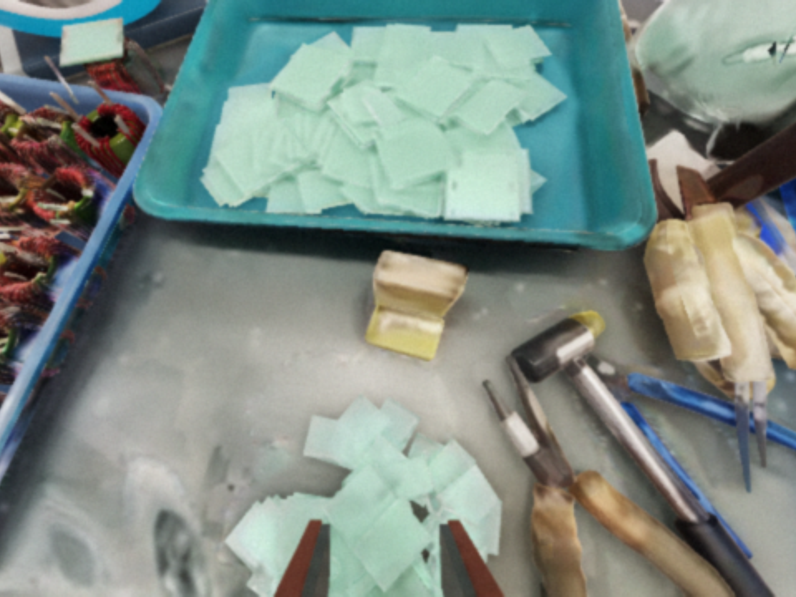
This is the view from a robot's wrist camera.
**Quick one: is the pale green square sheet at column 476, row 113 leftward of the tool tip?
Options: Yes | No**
No

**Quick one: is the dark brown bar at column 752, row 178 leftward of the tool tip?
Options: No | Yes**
No

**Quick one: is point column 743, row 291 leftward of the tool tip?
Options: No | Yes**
No

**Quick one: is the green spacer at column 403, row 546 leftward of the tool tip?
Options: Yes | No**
No

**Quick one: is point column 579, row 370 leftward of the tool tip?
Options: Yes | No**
No

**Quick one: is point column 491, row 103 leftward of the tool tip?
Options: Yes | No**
No

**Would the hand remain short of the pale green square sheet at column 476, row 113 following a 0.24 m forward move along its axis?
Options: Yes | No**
No

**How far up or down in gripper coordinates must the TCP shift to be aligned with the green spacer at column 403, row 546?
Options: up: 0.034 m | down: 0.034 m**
down: 0.034 m

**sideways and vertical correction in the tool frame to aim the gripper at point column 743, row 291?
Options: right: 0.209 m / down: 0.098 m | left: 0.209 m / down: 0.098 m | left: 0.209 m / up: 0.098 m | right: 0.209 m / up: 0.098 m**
right: 0.209 m / up: 0.098 m

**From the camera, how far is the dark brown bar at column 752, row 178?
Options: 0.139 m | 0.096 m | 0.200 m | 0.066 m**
0.200 m

